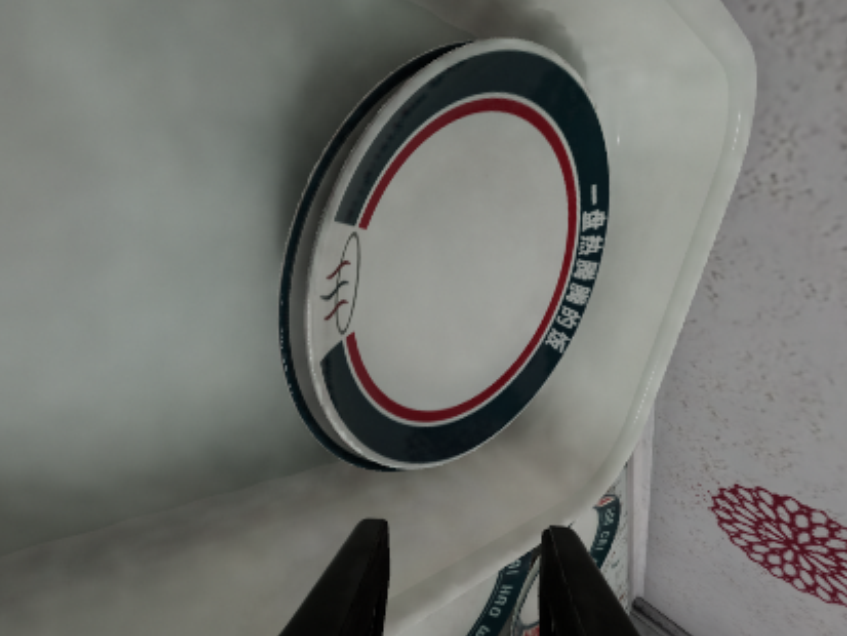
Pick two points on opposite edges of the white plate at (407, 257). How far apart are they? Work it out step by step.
Actual size ≈ 17.1 cm
Opposite edges: (386, 465), (528, 41)
Size in pixels = sqrt((528 - 386)^2 + (465 - 41)^2) = 447 px
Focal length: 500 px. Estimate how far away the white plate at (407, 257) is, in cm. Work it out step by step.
Depth = focal length * actual size / size in pixels = 500 * 17.1 / 447 = 19.1 cm
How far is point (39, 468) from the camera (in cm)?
14.9
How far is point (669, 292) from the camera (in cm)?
28.5
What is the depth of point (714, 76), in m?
0.238
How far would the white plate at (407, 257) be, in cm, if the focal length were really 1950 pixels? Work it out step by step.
Depth = focal length * actual size / size in pixels = 1950 * 17.1 / 447 = 74.6 cm
